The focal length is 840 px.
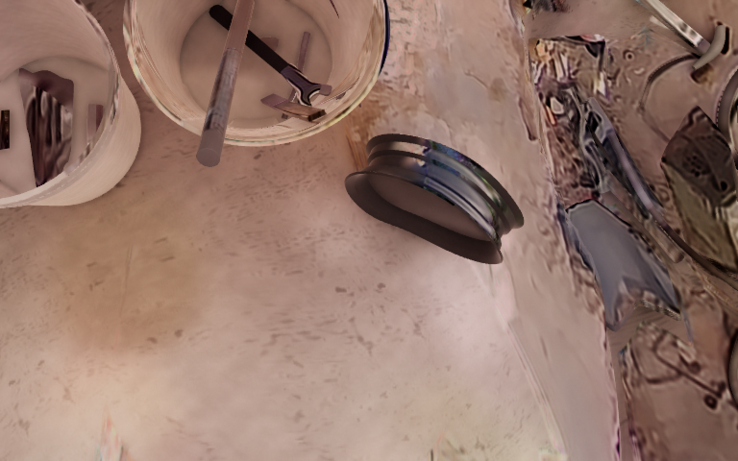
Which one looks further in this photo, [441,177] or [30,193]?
[441,177]

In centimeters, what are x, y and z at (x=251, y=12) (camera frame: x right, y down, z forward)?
(-18.4, -34.2, 132.1)

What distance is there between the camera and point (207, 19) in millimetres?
1362

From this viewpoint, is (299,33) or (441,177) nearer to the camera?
(441,177)

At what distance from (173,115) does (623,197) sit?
38.19 inches

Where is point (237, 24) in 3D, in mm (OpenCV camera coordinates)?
(-194, -305, 1248)

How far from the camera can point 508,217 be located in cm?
119.6

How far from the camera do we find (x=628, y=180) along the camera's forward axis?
1637mm

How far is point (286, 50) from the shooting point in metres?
1.38

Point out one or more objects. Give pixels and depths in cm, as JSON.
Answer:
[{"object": "dark plate", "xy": [49, 128], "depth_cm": 132.4}, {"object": "flat brown bar", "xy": [277, 104], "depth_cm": 126.5}, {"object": "pipe", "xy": [235, 37], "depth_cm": 120.6}, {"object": "open end wrench", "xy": [269, 57], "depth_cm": 128.0}]

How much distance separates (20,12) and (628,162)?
3.620 ft

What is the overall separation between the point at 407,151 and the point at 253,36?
336 mm

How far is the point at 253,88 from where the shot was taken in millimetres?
1372

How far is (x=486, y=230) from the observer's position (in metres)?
1.17

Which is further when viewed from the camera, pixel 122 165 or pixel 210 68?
pixel 210 68

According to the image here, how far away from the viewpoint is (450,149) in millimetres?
1127

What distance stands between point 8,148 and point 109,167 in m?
0.24

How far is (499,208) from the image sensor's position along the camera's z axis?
1.17 meters
